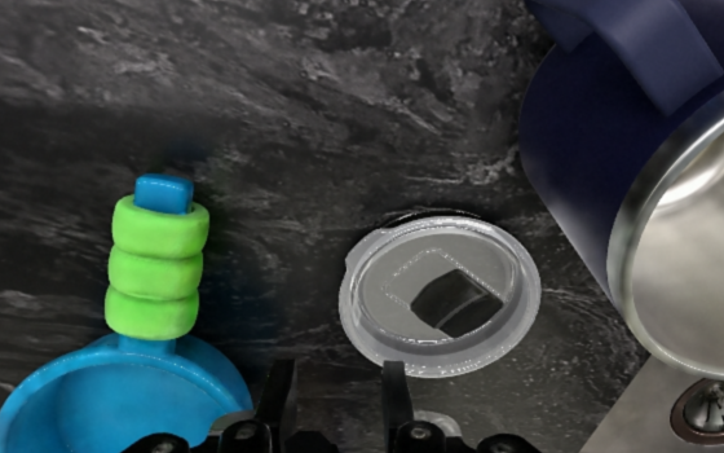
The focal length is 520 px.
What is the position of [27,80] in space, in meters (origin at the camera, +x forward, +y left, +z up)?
(0.199, 0.129, 0.056)

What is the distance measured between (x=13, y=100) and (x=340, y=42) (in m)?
0.13

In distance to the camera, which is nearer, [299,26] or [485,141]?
[299,26]

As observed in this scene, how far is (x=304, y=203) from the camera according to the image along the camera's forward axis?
227 millimetres

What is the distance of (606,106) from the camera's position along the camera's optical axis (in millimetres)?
140

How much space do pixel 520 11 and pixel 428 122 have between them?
52 millimetres

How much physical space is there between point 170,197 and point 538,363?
0.20 m

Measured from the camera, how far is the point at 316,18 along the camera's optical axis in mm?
189

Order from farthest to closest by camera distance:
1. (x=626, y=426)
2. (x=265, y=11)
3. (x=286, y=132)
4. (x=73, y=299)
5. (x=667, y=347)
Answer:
(x=626, y=426) → (x=73, y=299) → (x=286, y=132) → (x=265, y=11) → (x=667, y=347)

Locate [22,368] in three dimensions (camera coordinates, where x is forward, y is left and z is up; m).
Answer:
(0.275, 0.181, -0.075)

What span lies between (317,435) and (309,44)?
0.455 ft

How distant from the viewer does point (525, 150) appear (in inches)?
7.54

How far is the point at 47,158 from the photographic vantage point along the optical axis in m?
0.21

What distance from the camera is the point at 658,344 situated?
0.447 ft

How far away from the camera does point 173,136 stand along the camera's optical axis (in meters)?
0.21

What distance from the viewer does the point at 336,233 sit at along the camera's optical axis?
0.772 feet

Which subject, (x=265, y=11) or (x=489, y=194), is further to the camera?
(x=489, y=194)
